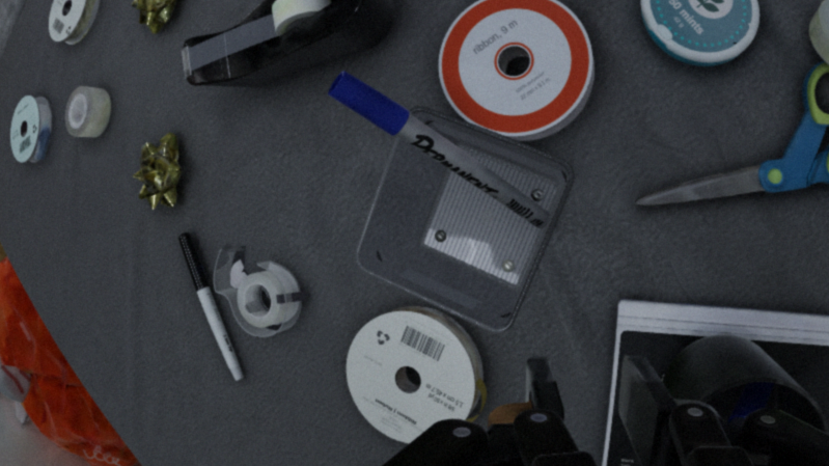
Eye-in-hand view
Does the tape roll located at (x=245, y=288) appear on the left or right relative to the tool tip? Return JSON.
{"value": "left"}

How far does the TCP still need to travel forward to reach the level of the tape roll located at (x=245, y=288)? (in cm) Return JSON.
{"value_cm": 22.8}

Say how far the tool tip is from the scissors located at (x=807, y=133). (in cm) Return JSON.
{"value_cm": 25.2}

I'm teleoperating. How do I nudge the gripper in its own frame to get to the gold bow located at (x=163, y=163)? (in cm) Return JSON. Positive means right and down and forward.
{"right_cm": -30.6, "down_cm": -7.2, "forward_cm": 25.7}

